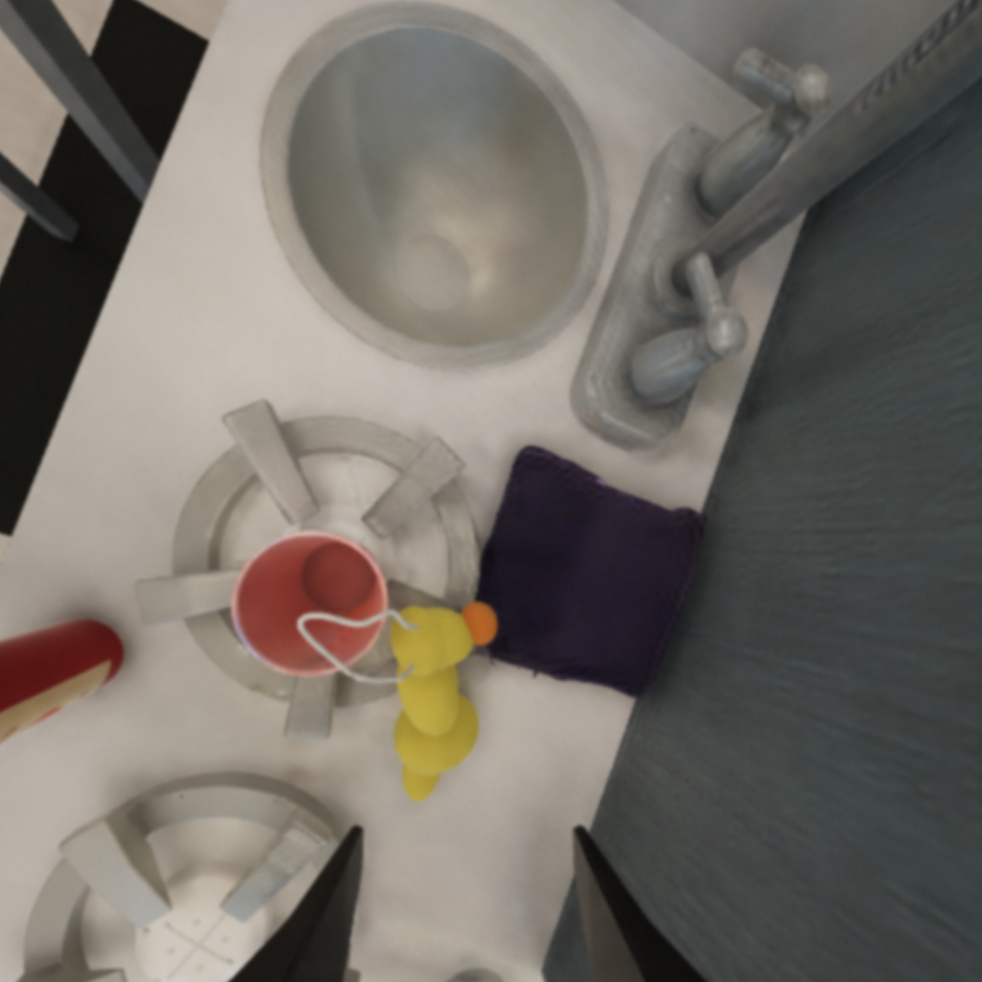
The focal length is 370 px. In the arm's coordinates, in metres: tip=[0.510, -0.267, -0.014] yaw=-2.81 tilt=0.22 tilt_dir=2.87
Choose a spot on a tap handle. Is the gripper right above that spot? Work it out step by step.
Tap handle: pixel (760, 149)
Spot straight below the gripper: (445, 740)
Offset right in the picture ≈ 0.133 m
Offset up in the picture ≈ 0.245 m
Picture right, in the arm's axes = (cos(yaw), sin(yaw)) = (cos(-2.81), sin(-2.81)) = (-0.946, -0.326)
Picture up, in the arm's axes = (-sin(yaw), cos(yaw)) = (0.326, -0.946)
Move = offset right × picture right + offset up × picture up = 0.133 × (-0.946, -0.326) + 0.245 × (0.326, -0.946) = (-0.046, -0.275) m
New position = tip + move = (0.510, -0.267) + (-0.046, -0.275) = (0.464, -0.542) m
Length of the move = √((-0.046)² + (-0.275)²) = 0.279 m
Lined up (within 0.02 m)? 0.279 ≥ 0.02, so no
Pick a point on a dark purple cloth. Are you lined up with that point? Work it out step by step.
Dark purple cloth: pixel (612, 572)
Spot straight below the gripper: (445, 740)
Offset right in the picture ≈ 0.089 m
Offset up in the picture ≈ 0.062 m
Picture right, in the arm's axes = (cos(yaw), sin(yaw)) = (cos(-2.81), sin(-2.81)) = (-0.946, -0.326)
Picture up, in the arm's axes = (-sin(yaw), cos(yaw)) = (0.326, -0.946)
Move = offset right × picture right + offset up × picture up = 0.089 × (-0.946, -0.326) + 0.062 × (0.326, -0.946) = (-0.064, -0.088) m
New position = tip + move = (0.510, -0.267) + (-0.064, -0.088) = (0.446, -0.355) m
Length of the move = √((-0.064)² + (-0.088)²) = 0.109 m
Lined up (within 0.02 m)? 0.109 ≥ 0.02, so no
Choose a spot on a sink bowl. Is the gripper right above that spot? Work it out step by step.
Sink bowl: pixel (486, 172)
Spot straight below the gripper: (445, 740)
Offset right in the picture ≈ 0.033 m
Offset up in the picture ≈ 0.290 m
Picture right, in the arm's axes = (cos(yaw), sin(yaw)) = (cos(-2.81), sin(-2.81)) = (-0.946, -0.326)
Picture up, in the arm's axes = (-sin(yaw), cos(yaw)) = (0.326, -0.946)
Move = offset right × picture right + offset up × picture up = 0.033 × (-0.946, -0.326) + 0.290 × (0.326, -0.946) = (0.063, -0.285) m
New position = tip + move = (0.510, -0.267) + (0.063, -0.285) = (0.573, -0.552) m
Length of the move = √(0.063² + (-0.285)²) = 0.292 m
Lined up (within 0.02 m)? 0.292 ≥ 0.02, so no
